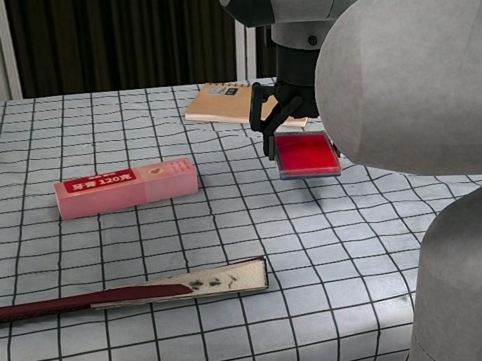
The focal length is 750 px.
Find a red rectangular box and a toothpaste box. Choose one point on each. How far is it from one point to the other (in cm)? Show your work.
Red rectangular box: at (296, 150), depth ≈ 101.5 cm
Toothpaste box: at (172, 174), depth ≈ 102.1 cm
Difference across the image ≈ 17.2 cm
Depth difference = 102.1 − 101.5 = 0.6 cm
Total distance = √(difference across the image² + depth difference²) = √(17.2² + 0.6²) = 17.2 cm
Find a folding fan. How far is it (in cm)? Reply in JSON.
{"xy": [223, 280], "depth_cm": 82.7}
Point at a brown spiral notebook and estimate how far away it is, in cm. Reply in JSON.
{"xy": [206, 103], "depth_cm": 129.7}
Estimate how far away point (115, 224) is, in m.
0.967
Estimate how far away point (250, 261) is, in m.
0.838
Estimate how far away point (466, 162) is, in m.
0.426
